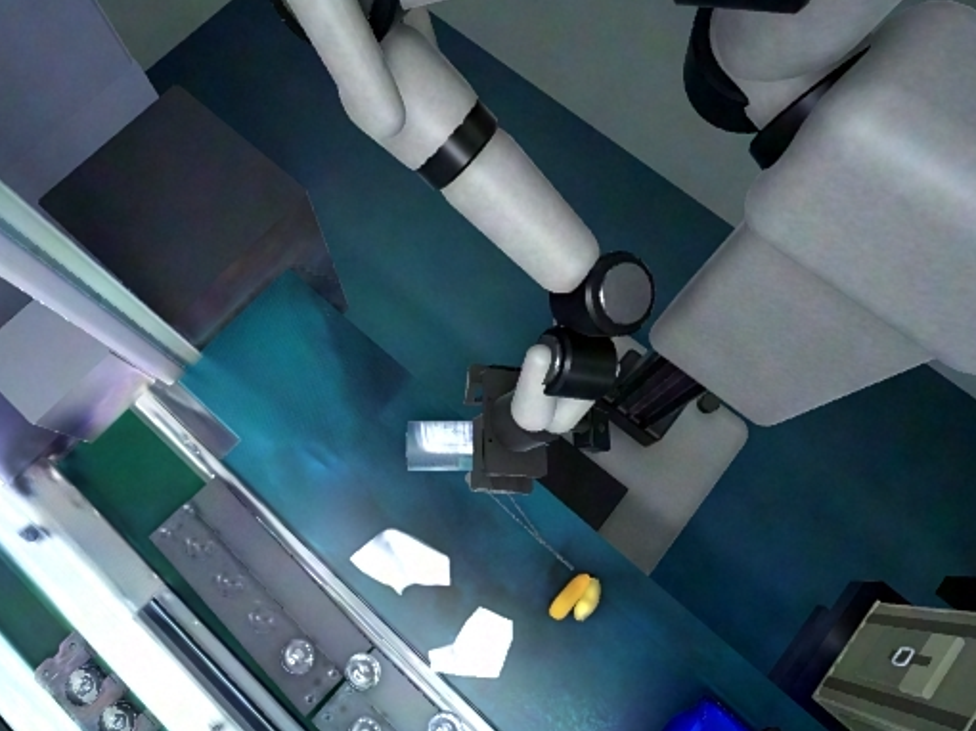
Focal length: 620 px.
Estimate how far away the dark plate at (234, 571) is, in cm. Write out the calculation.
True size ≈ 26.6 cm
Edge pixels: (182, 506), (339, 680)
Size in the image = √((339 - 182)² + (680 - 506)²) = 234 px
Distance = focal length · true size / size in the image = 620 · 26.6 / 234 = 70.5 cm
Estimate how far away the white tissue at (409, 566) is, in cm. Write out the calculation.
True size ≈ 9.7 cm
Edge pixels: (369, 543), (442, 585)
Size in the image = √((442 - 369)² + (585 - 543)²) = 84 px
Distance = focal length · true size / size in the image = 620 · 9.7 / 84 = 71.6 cm
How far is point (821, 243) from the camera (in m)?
0.388
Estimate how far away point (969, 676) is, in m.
0.724
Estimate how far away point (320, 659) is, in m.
0.676
